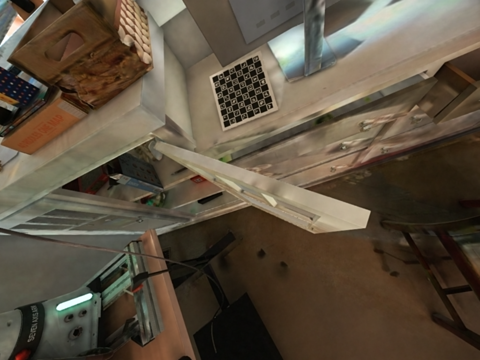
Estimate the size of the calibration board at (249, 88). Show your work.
True size ≈ 17.6 cm
Opposite edges: (215, 99), (269, 82)
Size in the image = √((269 − 215)² + (99 − 82)²) = 57 px
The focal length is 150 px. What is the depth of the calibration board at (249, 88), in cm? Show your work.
Depth = focal length × true size / size in the image = 150 × 17.6 / 57 = 46.3 cm
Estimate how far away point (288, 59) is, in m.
0.474
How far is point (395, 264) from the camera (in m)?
0.873
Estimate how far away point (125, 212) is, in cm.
81.5
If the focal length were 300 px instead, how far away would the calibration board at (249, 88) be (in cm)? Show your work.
Depth = focal length × true size / size in the image = 300 × 17.6 / 57 = 92.6 cm
